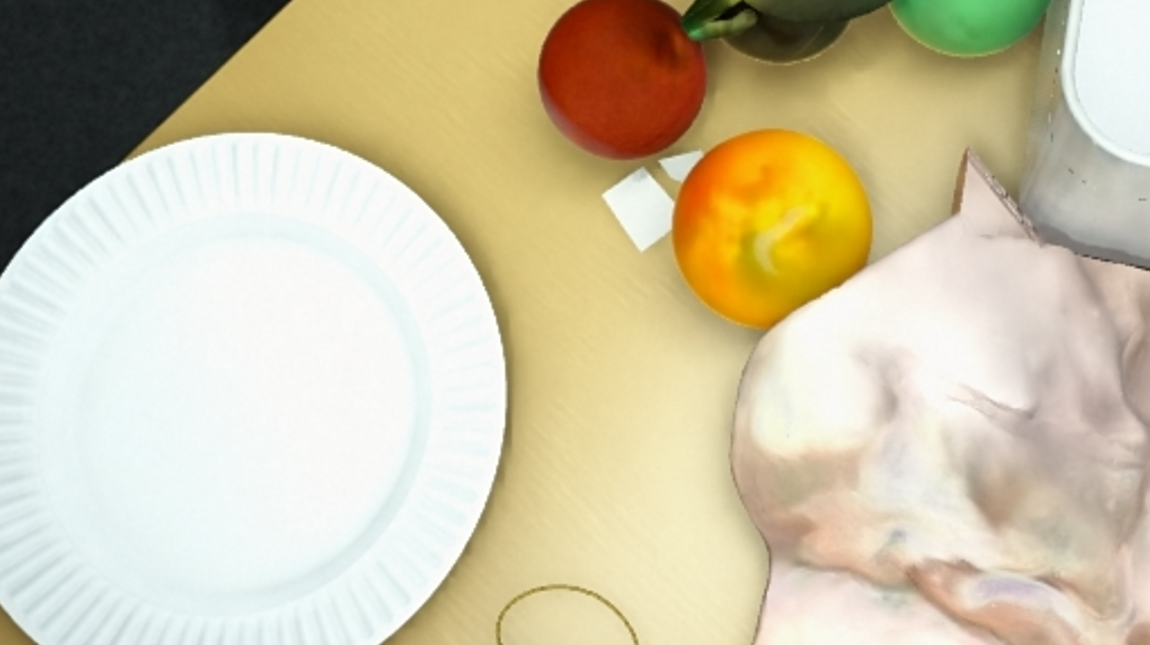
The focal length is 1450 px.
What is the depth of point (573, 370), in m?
0.626
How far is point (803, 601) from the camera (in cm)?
59.0
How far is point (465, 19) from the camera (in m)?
0.674
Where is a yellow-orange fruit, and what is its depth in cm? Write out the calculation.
Location: (803, 244)
Edge pixels: (681, 274), (854, 169)
Size in the image = sqrt((854 - 681)**2 + (274 - 169)**2) = 202 px
True size ~ 8.4 cm
Depth = focal length * true size / size in the image = 1450 * 8.4 / 202 = 60.3 cm
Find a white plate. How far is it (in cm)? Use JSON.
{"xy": [296, 431], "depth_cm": 61.9}
